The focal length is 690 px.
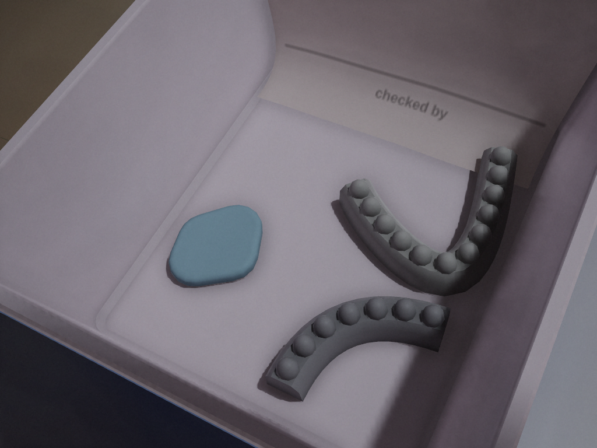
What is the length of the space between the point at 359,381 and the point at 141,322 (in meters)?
0.078

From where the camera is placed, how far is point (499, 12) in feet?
0.776

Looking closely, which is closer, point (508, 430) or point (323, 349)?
point (508, 430)

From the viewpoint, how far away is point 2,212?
0.196 metres

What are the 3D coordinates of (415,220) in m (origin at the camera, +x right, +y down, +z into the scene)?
(0.043, -0.001, 0.249)

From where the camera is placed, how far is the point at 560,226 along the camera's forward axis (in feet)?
0.586

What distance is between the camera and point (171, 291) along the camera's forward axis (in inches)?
9.54

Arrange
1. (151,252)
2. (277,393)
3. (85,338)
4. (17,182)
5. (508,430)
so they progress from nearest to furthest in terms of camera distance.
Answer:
(508,430), (85,338), (17,182), (277,393), (151,252)

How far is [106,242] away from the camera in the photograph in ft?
0.767

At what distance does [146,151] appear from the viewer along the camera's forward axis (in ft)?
0.786

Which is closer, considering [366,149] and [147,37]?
[147,37]

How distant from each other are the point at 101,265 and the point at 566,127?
17.3 centimetres

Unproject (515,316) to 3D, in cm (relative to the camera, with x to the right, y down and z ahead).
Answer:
(5.6, 2.4, 17.8)

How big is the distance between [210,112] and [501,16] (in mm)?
111

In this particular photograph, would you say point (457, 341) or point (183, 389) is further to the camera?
point (457, 341)

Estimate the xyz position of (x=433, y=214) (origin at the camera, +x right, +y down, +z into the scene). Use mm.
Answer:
(49, -3, 249)

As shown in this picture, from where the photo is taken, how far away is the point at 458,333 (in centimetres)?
22.4

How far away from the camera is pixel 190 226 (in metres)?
0.250

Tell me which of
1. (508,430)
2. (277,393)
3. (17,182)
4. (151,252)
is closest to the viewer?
(508,430)

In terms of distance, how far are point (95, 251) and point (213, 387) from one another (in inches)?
2.37

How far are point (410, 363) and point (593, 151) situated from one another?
8.5cm

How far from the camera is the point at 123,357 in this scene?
0.517ft

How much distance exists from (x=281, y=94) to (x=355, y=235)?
0.073 metres
